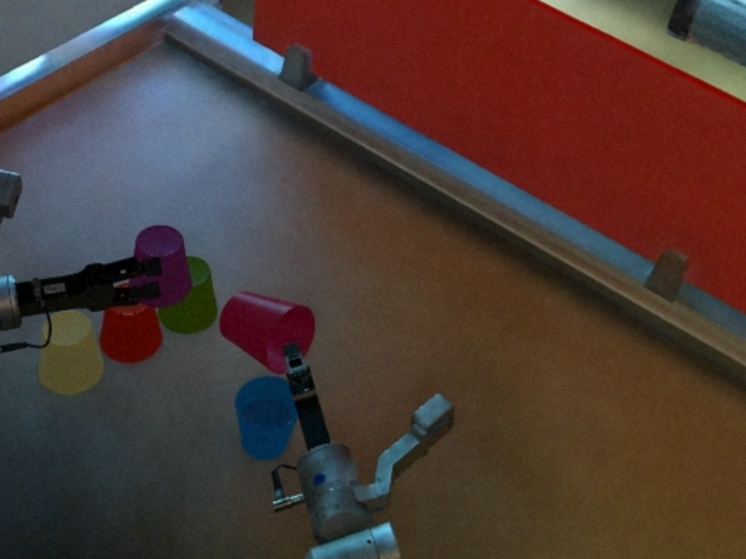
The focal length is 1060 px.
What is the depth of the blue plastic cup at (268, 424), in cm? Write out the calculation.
Physical size ≈ 10.0 cm
Edge pixels: (260, 376), (274, 458)
Apparent size = sqrt((274 - 260)^2 + (458 - 376)^2) = 83 px
Distance from the camera = focal length * physical size / apparent size = 1060 * 10.0 / 83 = 127.7 cm
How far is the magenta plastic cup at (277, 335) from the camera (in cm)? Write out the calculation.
Physical size ≈ 10.2 cm
Edge pixels: (220, 322), (311, 344)
Apparent size = sqrt((311 - 220)^2 + (344 - 322)^2) = 94 px
Distance from the camera = focal length * physical size / apparent size = 1060 * 10.2 / 94 = 115.0 cm
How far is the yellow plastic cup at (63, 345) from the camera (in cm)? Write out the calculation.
Physical size ≈ 10.1 cm
Edge pixels: (53, 314), (78, 392)
Apparent size = sqrt((78 - 53)^2 + (392 - 314)^2) = 82 px
Distance from the camera = focal length * physical size / apparent size = 1060 * 10.1 / 82 = 130.6 cm
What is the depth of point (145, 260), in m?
1.142
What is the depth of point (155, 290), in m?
1.210
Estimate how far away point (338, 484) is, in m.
1.025
